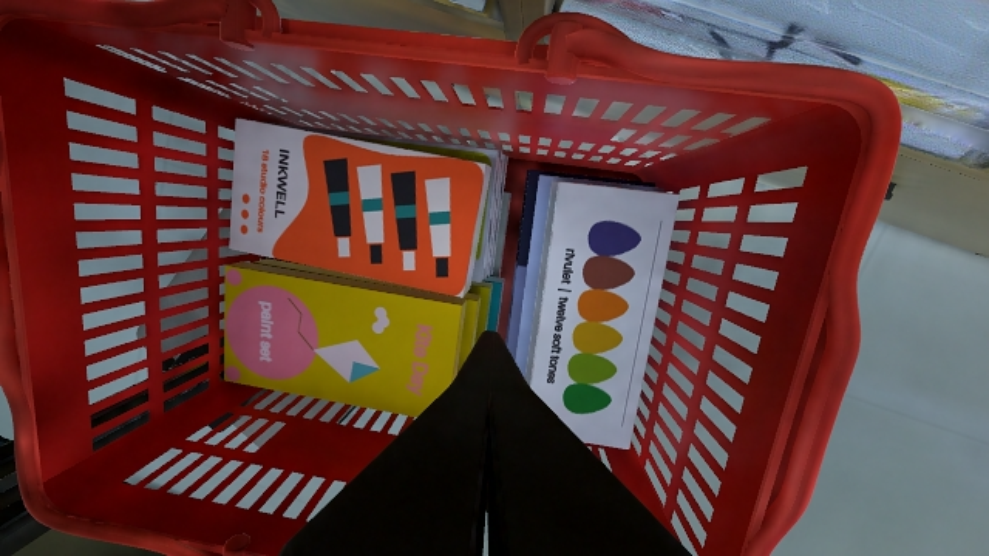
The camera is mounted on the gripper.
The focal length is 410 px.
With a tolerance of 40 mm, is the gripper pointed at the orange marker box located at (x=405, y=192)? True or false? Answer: False
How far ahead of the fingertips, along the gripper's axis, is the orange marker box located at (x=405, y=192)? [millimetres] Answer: 232 mm
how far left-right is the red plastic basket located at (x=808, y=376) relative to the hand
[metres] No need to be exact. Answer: Right by 0.15 m
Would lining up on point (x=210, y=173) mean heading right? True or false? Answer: False
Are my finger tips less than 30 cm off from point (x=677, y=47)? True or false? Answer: False
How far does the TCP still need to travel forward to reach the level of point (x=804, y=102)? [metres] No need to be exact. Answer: 0.10 m
